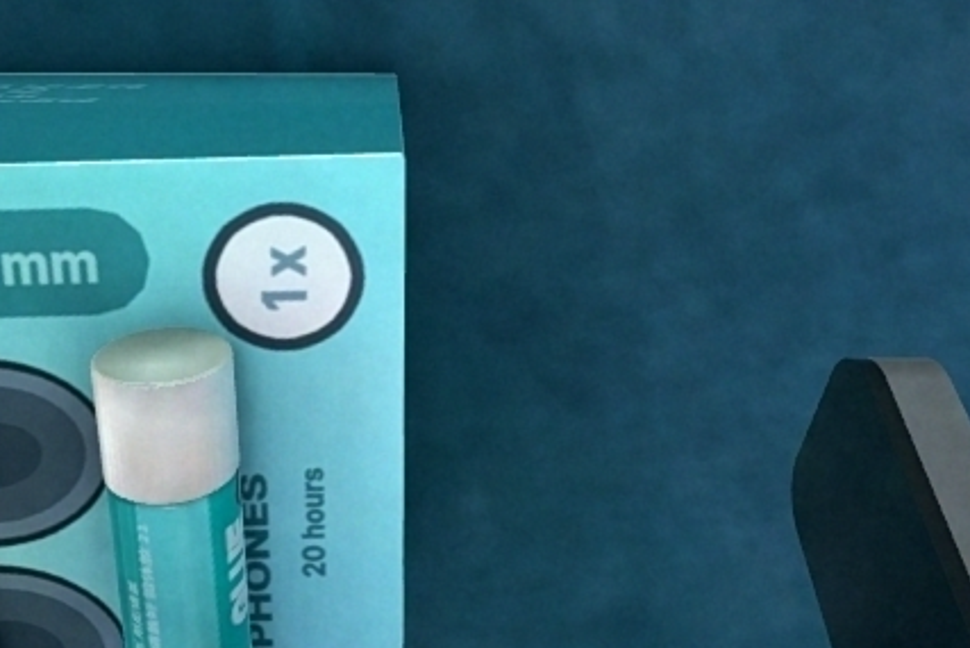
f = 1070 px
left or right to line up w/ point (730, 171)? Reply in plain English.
right
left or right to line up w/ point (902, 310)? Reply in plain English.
right
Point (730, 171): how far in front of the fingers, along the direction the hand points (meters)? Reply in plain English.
0.172 m more.
